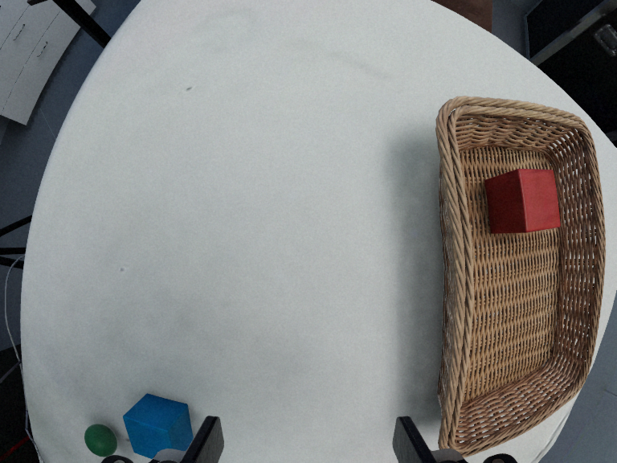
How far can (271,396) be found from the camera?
0.214m

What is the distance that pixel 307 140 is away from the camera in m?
0.220

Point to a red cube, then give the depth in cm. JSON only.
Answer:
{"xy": [531, 192], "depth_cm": 16.0}

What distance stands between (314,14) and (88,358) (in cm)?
45.1

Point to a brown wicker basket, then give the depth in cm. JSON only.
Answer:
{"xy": [513, 274], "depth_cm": 21.0}

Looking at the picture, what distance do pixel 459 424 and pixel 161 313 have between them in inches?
11.54

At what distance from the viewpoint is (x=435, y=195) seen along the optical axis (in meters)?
0.218

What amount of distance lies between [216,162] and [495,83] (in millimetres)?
306

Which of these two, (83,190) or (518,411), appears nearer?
(518,411)

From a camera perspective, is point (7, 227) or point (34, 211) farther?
point (7, 227)

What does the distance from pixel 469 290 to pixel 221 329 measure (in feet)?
0.643

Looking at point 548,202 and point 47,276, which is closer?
point 548,202

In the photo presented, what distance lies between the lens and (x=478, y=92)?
221 millimetres

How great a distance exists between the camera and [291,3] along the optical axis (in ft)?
0.734

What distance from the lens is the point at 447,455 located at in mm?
72

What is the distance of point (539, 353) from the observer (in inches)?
8.19

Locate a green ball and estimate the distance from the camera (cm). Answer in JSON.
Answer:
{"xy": [104, 436], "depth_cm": 18.5}

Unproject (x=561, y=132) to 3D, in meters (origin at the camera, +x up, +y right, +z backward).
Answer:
(0.097, 0.247, -0.172)

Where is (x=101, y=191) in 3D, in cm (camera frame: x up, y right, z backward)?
(4.0, -21.0, -21.9)

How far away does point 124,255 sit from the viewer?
0.217 m
